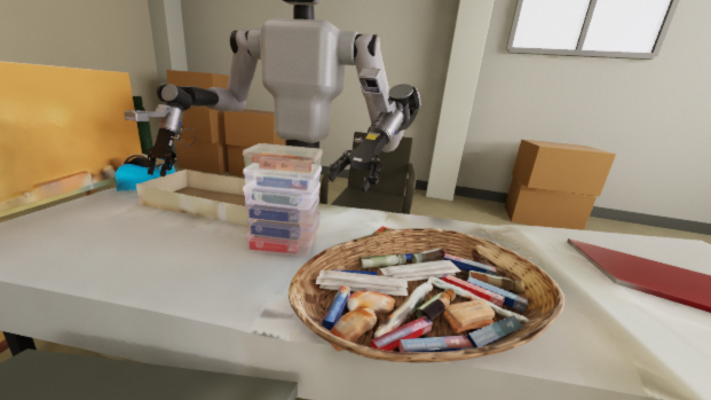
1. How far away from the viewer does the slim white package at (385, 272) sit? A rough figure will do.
59 centimeters from the camera.
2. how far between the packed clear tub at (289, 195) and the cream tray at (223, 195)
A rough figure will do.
About 50 centimeters.
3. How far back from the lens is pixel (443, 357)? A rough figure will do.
Maybe 38 centimeters.
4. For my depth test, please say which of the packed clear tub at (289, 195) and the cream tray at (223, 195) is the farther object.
I think the cream tray.
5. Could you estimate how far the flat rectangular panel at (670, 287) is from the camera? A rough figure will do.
Somewhere near 66 centimeters.
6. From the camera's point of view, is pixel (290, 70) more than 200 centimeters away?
no
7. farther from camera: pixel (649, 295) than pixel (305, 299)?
yes
